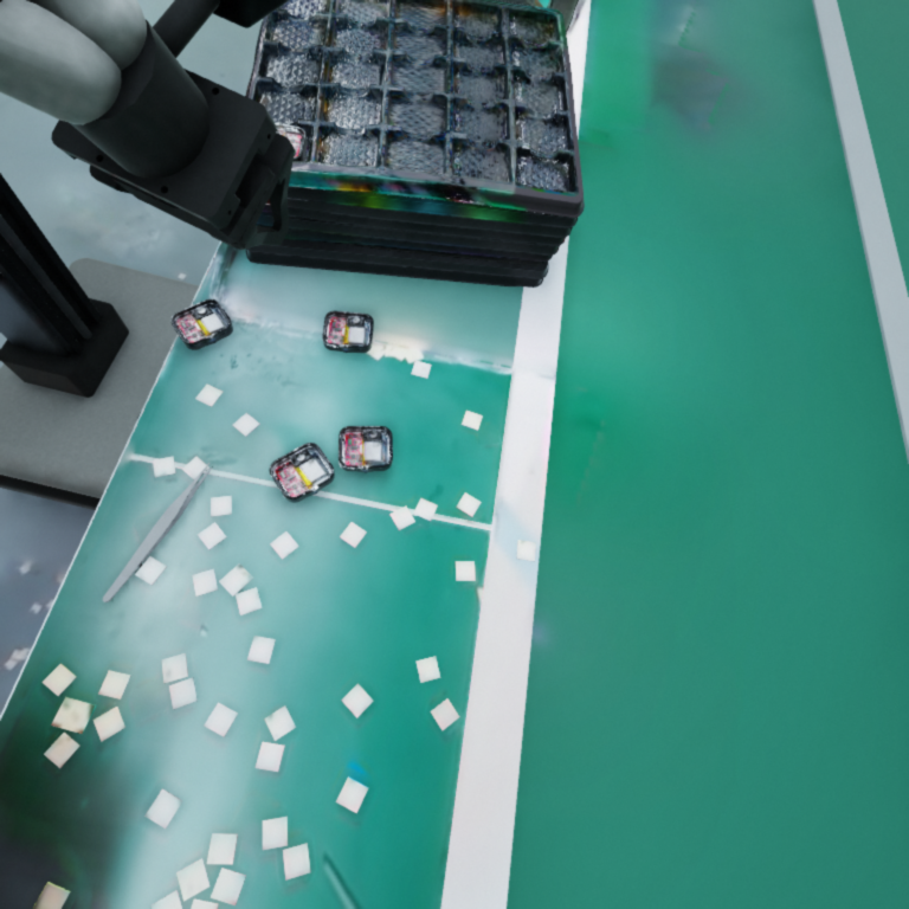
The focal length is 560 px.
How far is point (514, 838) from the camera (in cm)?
37.0
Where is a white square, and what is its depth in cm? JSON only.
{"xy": [224, 891], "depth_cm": 33.7}
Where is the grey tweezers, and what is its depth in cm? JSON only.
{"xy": [174, 513], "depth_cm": 41.7}
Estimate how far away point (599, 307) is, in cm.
56.7
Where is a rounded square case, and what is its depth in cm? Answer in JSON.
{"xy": [197, 323], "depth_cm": 48.8}
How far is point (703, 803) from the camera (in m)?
0.394
